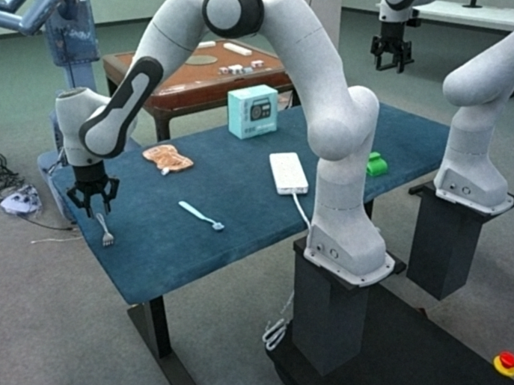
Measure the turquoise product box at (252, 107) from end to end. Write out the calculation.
Real size ≈ 19.5 cm
Edges: (252, 87), (252, 136)
Apparent size = 136 - 87 = 49 px
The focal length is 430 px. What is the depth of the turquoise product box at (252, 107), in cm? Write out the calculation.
Distance = focal length · real size / apparent size = 430 · 19.5 / 49 = 171.1 cm
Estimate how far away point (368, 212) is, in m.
2.068
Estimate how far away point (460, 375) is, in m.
1.382
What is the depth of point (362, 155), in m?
0.945
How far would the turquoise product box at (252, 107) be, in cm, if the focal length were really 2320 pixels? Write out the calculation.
Distance = focal length · real size / apparent size = 2320 · 19.5 / 49 = 923.3 cm
